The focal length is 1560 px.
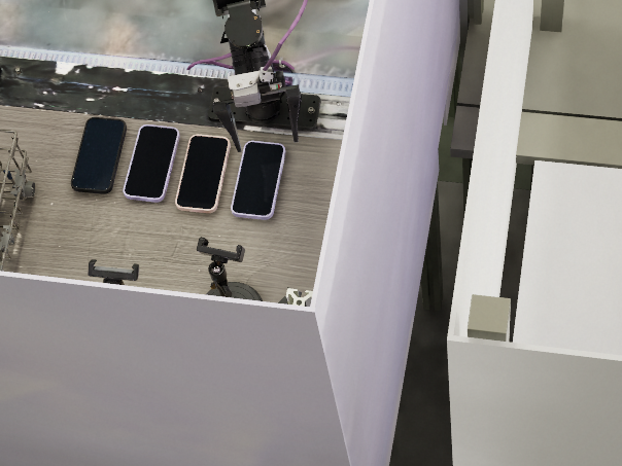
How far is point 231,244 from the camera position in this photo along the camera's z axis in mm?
2728

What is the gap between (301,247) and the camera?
2.71m

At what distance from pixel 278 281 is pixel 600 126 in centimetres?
63.4

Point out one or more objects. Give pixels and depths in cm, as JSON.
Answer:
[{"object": "grey wire dish rack", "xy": [8, 239], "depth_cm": 268.1}, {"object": "pink phone", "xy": [200, 164], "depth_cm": 279.2}, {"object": "lavender phone", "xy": [258, 185], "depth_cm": 276.1}, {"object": "black phone", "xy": [106, 131], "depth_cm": 284.2}]

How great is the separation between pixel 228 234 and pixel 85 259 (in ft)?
0.83

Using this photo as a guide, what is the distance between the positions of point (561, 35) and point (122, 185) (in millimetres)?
844

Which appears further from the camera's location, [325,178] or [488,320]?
[325,178]

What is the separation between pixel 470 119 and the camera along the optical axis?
2.79 metres

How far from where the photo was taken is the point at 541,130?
2768mm

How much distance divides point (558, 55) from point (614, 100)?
13.6 cm

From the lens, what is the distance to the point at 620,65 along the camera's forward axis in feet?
9.22

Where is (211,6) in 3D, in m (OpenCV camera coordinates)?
(-0.188, -0.429, 2.963)

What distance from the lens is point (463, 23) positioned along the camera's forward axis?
2885 millimetres

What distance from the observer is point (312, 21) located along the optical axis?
2.93 meters

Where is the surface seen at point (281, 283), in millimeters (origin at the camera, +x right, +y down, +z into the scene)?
(-50, 87, 2684)

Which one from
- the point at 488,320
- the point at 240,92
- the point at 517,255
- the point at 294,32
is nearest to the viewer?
the point at 488,320

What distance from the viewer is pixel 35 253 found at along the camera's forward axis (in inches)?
108.55

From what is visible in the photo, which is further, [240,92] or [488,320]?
[240,92]
